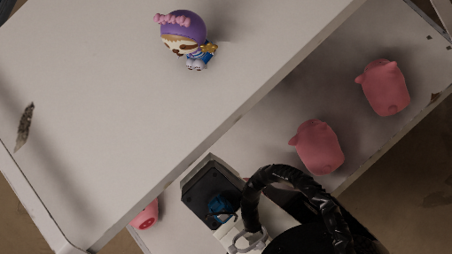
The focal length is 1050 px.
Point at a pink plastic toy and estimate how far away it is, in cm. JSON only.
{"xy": [309, 149], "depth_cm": 78.1}
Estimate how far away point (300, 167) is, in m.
0.809
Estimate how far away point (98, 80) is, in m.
0.712
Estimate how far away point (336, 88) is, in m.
0.821
